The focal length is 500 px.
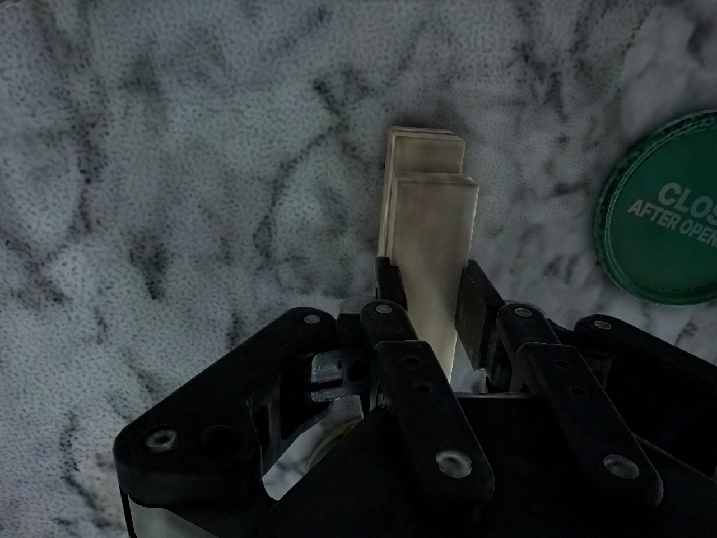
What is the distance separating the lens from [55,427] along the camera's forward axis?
251 millimetres

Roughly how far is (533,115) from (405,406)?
0.520 ft

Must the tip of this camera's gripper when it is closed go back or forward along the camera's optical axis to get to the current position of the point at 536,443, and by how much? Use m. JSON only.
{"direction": "back", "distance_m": 0.086}

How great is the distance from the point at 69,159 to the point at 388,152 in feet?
0.42

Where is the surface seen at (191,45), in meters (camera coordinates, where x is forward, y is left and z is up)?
(0.188, 0.063, 0.084)

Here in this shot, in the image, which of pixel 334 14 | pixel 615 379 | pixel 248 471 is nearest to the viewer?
pixel 248 471

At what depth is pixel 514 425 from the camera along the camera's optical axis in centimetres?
9.2

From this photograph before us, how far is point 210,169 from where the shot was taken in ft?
0.67

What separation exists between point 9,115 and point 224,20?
93 millimetres

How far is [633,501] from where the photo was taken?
7.0 cm

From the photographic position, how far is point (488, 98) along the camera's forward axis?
7.84 inches

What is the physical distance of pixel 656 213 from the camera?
216mm

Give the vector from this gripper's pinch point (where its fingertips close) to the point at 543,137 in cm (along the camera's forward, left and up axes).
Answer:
(3.2, -5.5, 5.9)

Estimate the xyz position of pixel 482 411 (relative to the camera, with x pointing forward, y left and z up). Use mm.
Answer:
(95, -24, -27)

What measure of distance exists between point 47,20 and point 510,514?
21.6 centimetres

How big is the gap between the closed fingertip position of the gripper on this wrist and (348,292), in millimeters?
62

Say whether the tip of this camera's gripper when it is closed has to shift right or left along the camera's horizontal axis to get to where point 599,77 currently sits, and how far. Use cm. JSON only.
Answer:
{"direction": "right", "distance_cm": 7.4}

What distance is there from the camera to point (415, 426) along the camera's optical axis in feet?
0.26

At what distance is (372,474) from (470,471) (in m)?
0.02

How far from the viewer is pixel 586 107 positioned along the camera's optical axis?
0.663 feet

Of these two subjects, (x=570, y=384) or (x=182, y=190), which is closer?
(x=570, y=384)

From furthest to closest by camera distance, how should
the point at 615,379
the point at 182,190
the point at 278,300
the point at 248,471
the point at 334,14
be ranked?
the point at 278,300 > the point at 182,190 > the point at 334,14 > the point at 615,379 > the point at 248,471

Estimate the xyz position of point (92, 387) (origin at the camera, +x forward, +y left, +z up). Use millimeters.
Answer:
(243, 130, -58)

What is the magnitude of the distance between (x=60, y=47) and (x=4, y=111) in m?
0.04

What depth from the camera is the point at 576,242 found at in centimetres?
22.4

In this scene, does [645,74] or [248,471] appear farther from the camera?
[645,74]

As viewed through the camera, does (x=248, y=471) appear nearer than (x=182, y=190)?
Yes
